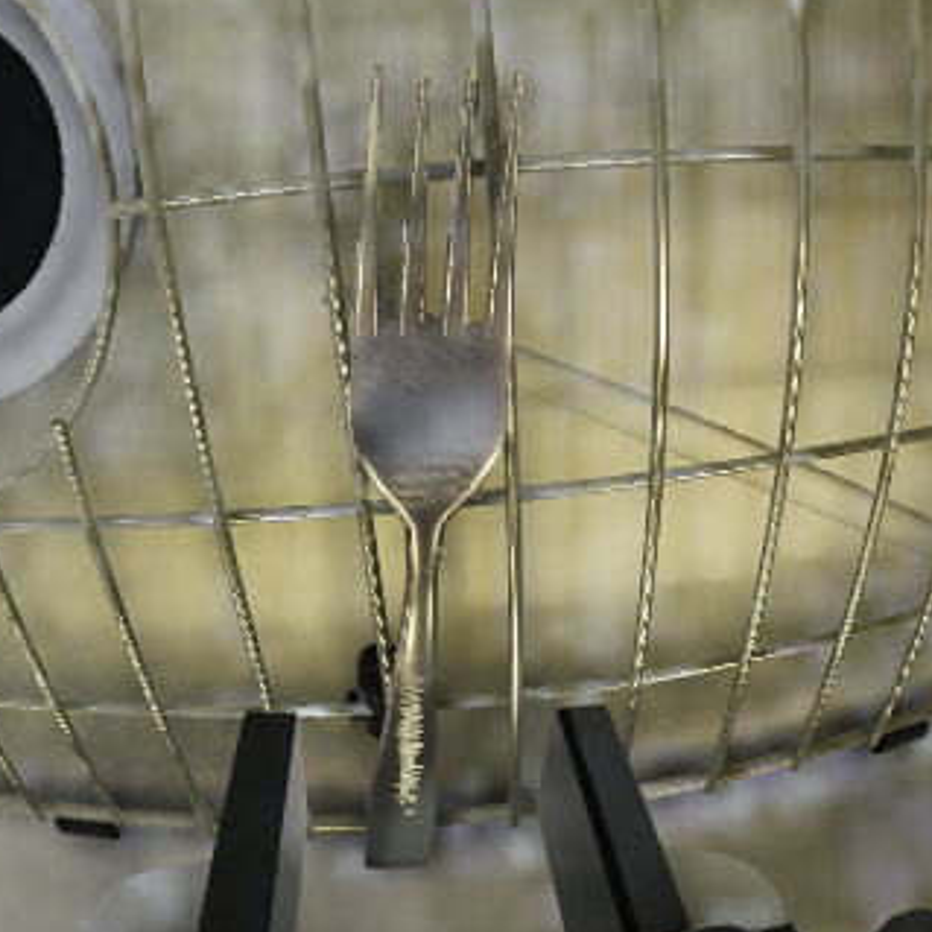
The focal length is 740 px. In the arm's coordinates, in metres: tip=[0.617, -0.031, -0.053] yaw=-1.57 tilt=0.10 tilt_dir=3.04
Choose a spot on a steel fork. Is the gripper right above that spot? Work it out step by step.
Steel fork: at (439, 460)
Spot straight below the gripper: (416, 596)
Offset right in the picture ≈ 0.003 m
Offset up in the picture ≈ 0.026 m
Picture right, in the arm's axes = (cos(yaw), sin(yaw)) = (cos(-1.57), sin(-1.57)) = (0.001, -1.000)
Picture up, in the arm's axes = (-sin(yaw), cos(yaw)) = (1.000, 0.001)
Move = offset right * picture right + offset up * picture up = 0.003 * (0.001, -1.000) + 0.026 * (1.000, 0.001) = (0.026, -0.003) m
New position = tip + move = (0.617, -0.031) + (0.026, -0.003) = (0.643, -0.034) m
Distance to move = sqrt(0.026^2 + (-0.003)^2) = 0.026 m
Lined up (within 0.02 m)? 0.026 >= 0.02, so no
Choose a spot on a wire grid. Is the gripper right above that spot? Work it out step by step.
Wire grid: at (375, 679)
Spot straight below the gripper: (416, 596)
Offset right in the picture ≈ -0.007 m
Offset up in the picture ≈ -0.037 m
Picture right, in the arm's axes = (cos(yaw), sin(yaw)) = (cos(-1.57), sin(-1.57)) = (0.001, -1.000)
Picture up, in the arm's axes = (-sin(yaw), cos(yaw)) = (1.000, 0.001)
Move = offset right * picture right + offset up * picture up = -0.007 * (0.001, -1.000) + (-0.037) * (1.000, 0.001) = (-0.037, 0.007) m
New position = tip + move = (0.617, -0.031) + (-0.037, 0.007) = (0.580, -0.024) m
Distance to move = sqrt((-0.037)^2 + 0.007^2) = 0.038 m
Lined up (within 0.02 m)? 0.038 >= 0.02, so no
